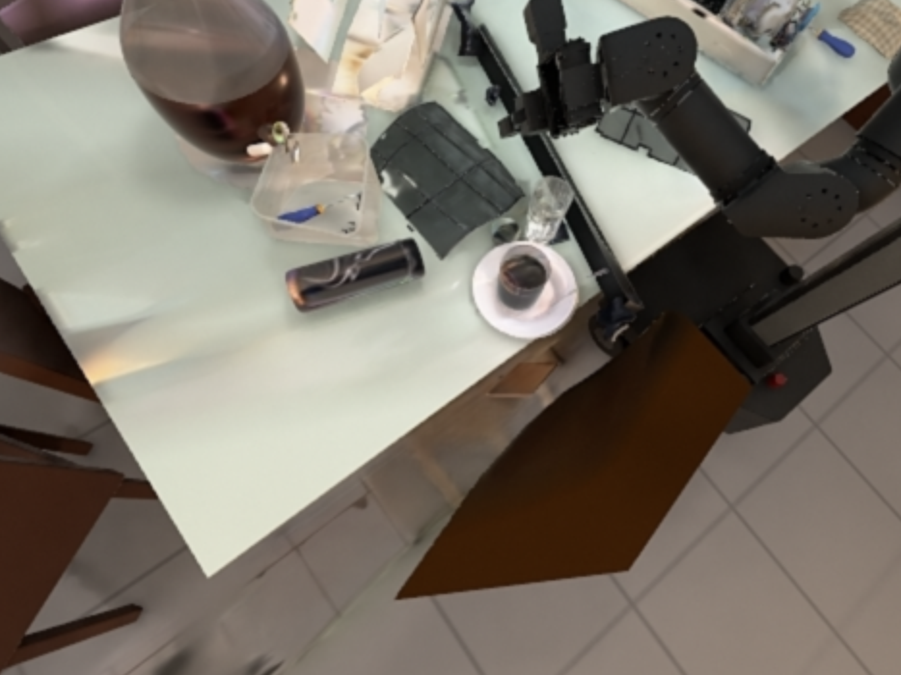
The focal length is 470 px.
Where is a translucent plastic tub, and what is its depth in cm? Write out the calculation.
Position in the image: (334, 157)
Edge pixels: (312, 242), (321, 133)
Apparent size = sqrt((321 - 312)**2 + (242 - 133)**2) = 109 px
Physical size ~ 19.0 cm
Distance from the camera = focal length * physical size / apparent size = 470 * 19.0 / 109 = 81.9 cm
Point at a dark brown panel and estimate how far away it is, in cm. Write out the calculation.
Position in the image: (591, 471)
Edge pixels: (496, 588), (712, 345)
Apparent size = sqrt((712 - 496)**2 + (588 - 345)**2) = 325 px
Physical size ~ 74.3 cm
Distance from the camera = focal length * physical size / apparent size = 470 * 74.3 / 325 = 107.4 cm
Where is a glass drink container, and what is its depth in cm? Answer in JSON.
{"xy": [207, 27], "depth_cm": 64.5}
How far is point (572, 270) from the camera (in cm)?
85.7
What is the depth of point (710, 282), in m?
1.46
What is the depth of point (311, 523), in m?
1.37
